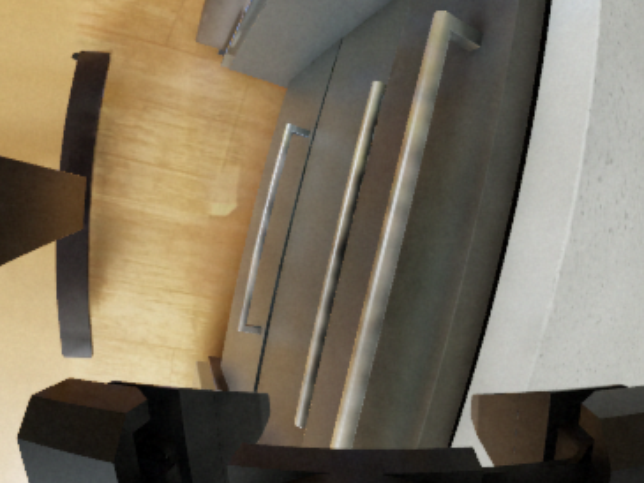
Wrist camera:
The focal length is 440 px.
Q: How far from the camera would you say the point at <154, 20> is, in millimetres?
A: 898
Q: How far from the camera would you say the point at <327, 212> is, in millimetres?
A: 535
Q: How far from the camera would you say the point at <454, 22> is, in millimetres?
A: 234
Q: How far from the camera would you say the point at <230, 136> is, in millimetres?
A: 995
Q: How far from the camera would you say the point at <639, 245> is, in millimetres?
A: 202
